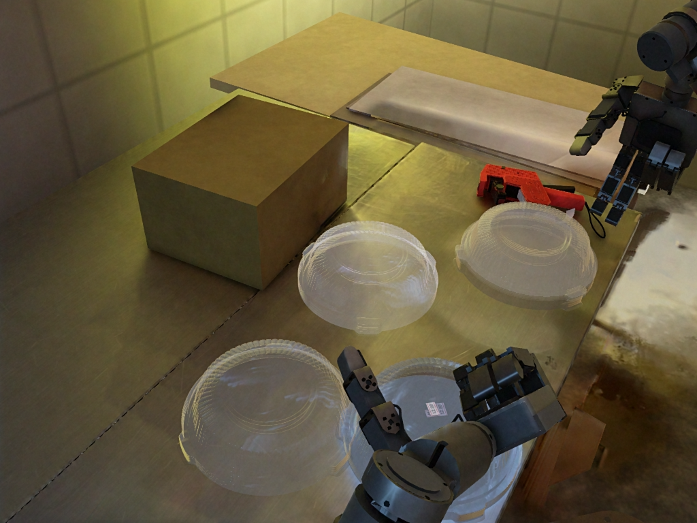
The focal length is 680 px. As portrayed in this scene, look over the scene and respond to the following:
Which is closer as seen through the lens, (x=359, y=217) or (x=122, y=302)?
(x=122, y=302)

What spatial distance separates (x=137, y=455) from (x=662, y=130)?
3.154ft

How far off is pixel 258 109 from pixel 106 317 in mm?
491

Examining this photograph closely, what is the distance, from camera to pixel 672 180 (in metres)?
1.140

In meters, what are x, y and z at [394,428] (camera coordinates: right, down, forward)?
(0.044, 0.162, 0.658)

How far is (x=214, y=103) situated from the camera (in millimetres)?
1720

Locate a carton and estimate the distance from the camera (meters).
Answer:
(205, 212), 1.125 meters

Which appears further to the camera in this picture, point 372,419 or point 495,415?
point 372,419

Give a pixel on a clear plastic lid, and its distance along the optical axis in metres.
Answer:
[555, 240], 1.184 metres

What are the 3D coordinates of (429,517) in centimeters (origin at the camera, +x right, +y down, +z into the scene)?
(5.1, 16.1, 42.7)

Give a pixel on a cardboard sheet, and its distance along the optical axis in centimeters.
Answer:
(571,176), 153.1 centimeters

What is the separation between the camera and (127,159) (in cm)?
149.4

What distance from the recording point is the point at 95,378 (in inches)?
39.81

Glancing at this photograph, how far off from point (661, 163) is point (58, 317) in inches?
40.50

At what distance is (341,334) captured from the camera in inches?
43.12

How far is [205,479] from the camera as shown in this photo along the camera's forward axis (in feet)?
2.893

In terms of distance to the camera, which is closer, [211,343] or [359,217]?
[211,343]

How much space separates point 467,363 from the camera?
849 millimetres

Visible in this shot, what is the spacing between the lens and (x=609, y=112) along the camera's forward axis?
112.1 centimetres

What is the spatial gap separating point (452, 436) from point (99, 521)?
20.99 inches
